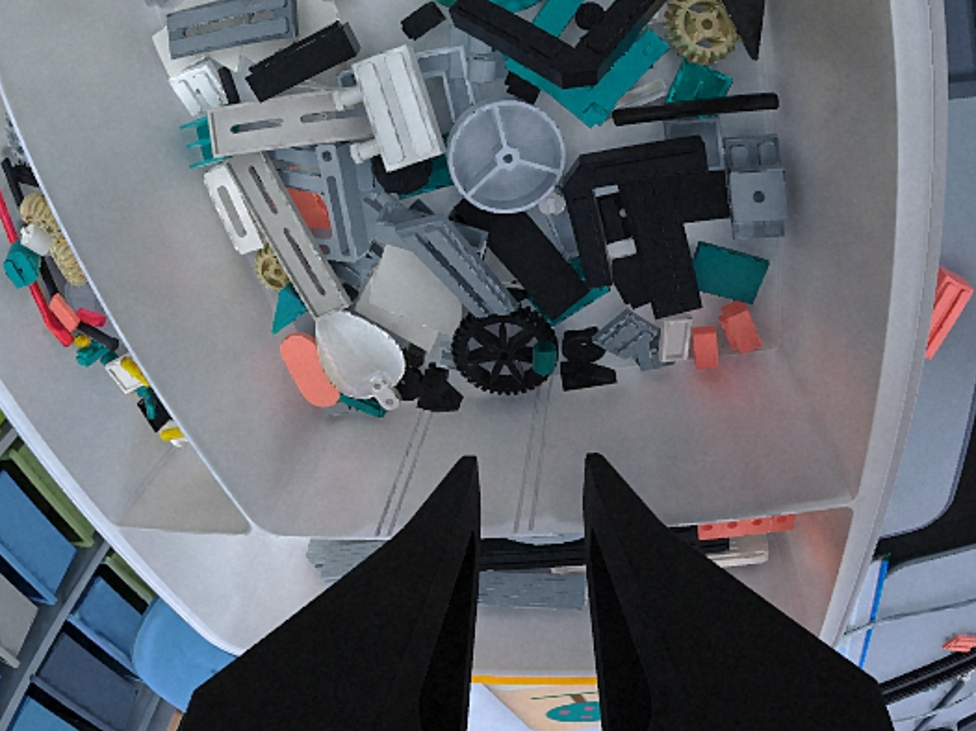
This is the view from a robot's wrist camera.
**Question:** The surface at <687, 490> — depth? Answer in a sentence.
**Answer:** It's roughly 161 mm from the lens.

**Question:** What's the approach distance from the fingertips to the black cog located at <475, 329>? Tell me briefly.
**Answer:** Roughly 87 mm ahead of the tips.

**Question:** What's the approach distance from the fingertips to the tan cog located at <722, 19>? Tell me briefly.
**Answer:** 76 mm ahead.

